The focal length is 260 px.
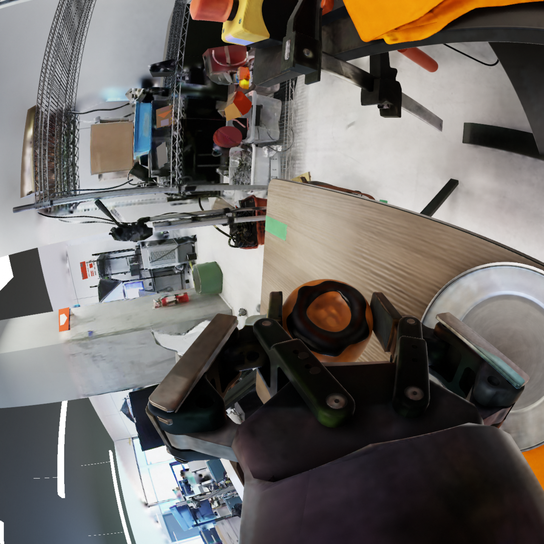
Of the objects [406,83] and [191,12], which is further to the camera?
[406,83]

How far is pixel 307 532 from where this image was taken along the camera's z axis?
0.087ft

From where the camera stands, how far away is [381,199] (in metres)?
0.992

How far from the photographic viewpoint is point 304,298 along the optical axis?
0.156 m

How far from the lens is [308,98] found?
4.055 feet

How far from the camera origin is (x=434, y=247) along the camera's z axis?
0.175 m

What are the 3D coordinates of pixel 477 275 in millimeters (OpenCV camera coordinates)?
(127, 2, 130)

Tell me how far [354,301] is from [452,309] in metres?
0.078

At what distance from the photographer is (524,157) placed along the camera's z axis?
1.509 ft

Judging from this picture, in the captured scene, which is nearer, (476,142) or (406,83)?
(476,142)

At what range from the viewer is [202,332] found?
0.104 meters

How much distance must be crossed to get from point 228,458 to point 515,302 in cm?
18.3

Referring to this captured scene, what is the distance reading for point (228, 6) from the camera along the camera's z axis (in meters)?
0.169

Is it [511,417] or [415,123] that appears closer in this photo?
[511,417]

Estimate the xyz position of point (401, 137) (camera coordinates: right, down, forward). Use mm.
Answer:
(494, -512, 838)

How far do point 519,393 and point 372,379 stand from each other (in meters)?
0.064

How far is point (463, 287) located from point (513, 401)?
9.5 cm
